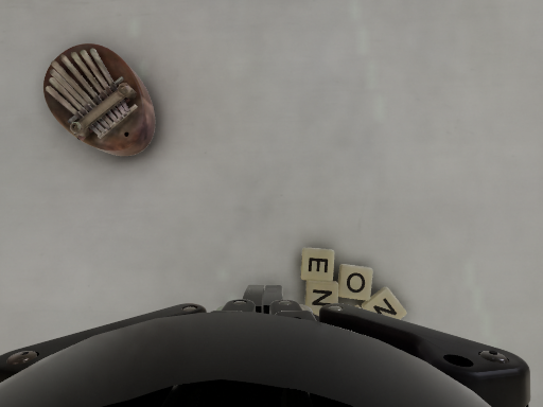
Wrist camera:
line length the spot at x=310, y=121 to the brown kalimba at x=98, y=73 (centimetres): 12.6
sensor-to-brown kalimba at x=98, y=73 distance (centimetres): 16.8
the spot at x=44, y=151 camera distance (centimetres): 19.2
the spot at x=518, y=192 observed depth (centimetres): 18.2
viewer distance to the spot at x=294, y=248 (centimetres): 18.3
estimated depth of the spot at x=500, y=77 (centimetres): 18.7
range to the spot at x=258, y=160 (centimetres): 18.8
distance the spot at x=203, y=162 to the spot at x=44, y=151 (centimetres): 10.4
